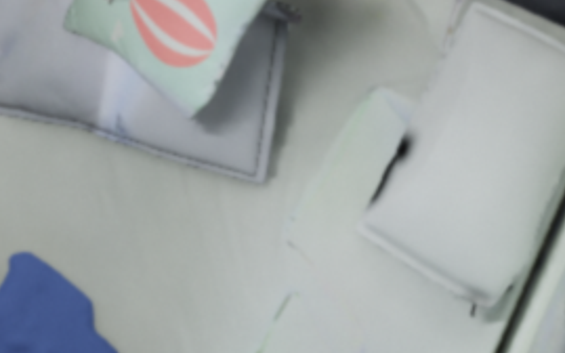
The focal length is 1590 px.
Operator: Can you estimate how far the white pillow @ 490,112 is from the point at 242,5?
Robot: Approximately 0.67 m.
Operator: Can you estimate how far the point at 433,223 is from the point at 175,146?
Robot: Approximately 0.65 m.
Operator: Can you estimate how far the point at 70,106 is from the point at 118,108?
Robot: Approximately 0.12 m.
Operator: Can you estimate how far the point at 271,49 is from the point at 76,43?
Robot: Approximately 0.46 m.
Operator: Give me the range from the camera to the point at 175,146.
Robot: I'd estimate 3.79 m.
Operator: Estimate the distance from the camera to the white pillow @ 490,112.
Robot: That's 3.67 m.
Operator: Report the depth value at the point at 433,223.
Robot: Its depth is about 3.65 m.
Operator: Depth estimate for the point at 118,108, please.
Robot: 3.77 m.
